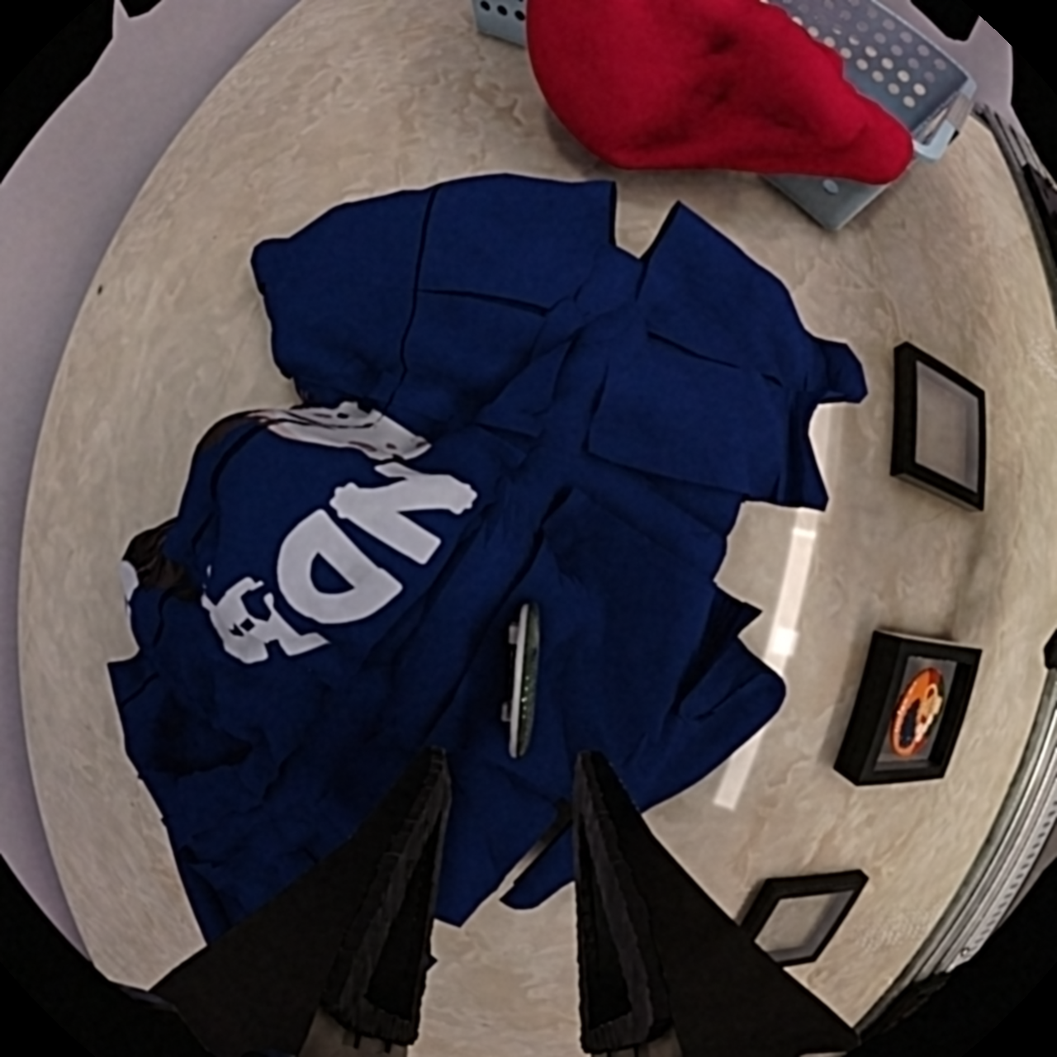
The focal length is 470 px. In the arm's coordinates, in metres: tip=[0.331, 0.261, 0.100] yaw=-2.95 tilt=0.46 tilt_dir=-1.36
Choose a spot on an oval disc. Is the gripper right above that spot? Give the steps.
Oval disc: at (921, 691)
Spot straight below the gripper: (515, 748)
Gap right in the image ≈ 0.182 m
Gap up in the image ≈ -0.011 m, after correcting for the viewing angle (in raw pixels, the point is above the landing spot)
Image right, in the arm's axes = (cos(yaw), sin(yaw)) = (cos(-2.95), sin(-2.95)) = (-0.982, -0.190)
Image up, in the arm's axes = (-sin(yaw), cos(yaw)) = (0.190, -0.982)
Move = gap right · image right + gap up · image up = 0.182 · (-0.982, -0.190) + (-0.011) · (0.190, -0.982) = (-0.181, -0.024) m
New position = tip + move = (0.331, 0.261) + (-0.181, -0.024) = (0.150, 0.237) m
Distance to move = √((-0.181)² + (-0.024)²) = 0.183 m
Lined up (within 0.02 m)? 0.183 ≥ 0.02, so no
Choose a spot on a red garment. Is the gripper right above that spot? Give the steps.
Red garment: at (763, 110)
Spot straight below the gripper: (515, 748)
Gap right in the image ≈ 0.073 m
Gap up in the image ≈ 0.198 m
Image right, in the arm's axes = (cos(yaw), sin(yaw)) = (cos(-2.95), sin(-2.95)) = (-0.982, -0.190)
Image up, in the arm's axes = (-sin(yaw), cos(yaw)) = (0.190, -0.982)
Move = gap right · image right + gap up · image up = 0.073 · (-0.982, -0.190) + 0.198 · (0.190, -0.982) = (-0.034, -0.208) m
New position = tip + move = (0.331, 0.261) + (-0.034, -0.208) = (0.297, 0.053) m
Distance to move = √((-0.034)² + (-0.208)²) = 0.211 m
Lined up (within 0.02 m)? 0.211 ≥ 0.02, so no
